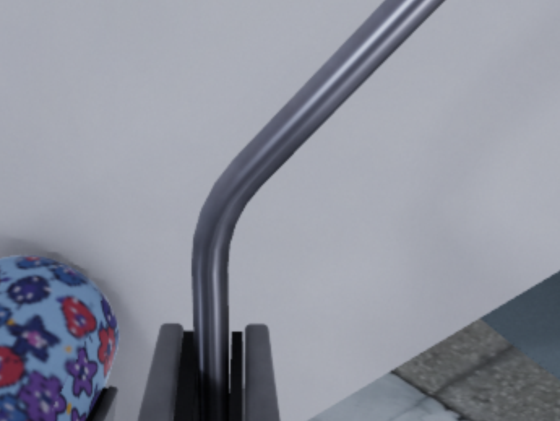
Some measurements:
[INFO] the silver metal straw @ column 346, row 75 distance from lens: 121 mm
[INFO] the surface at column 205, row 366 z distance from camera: 144 mm
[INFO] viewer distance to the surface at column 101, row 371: 357 mm
